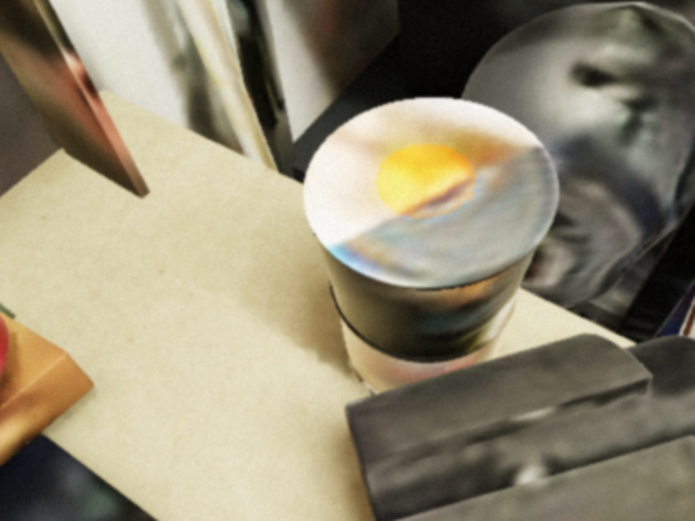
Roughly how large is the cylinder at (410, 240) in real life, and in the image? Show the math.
True size ≈ 11.4 cm
Edge pixels: (366, 344), (469, 102)
Size in the image = √((469 - 366)² + (344 - 102)²) = 263 px
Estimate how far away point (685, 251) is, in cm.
49.0
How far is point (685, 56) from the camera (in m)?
0.48
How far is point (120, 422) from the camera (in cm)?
32.0
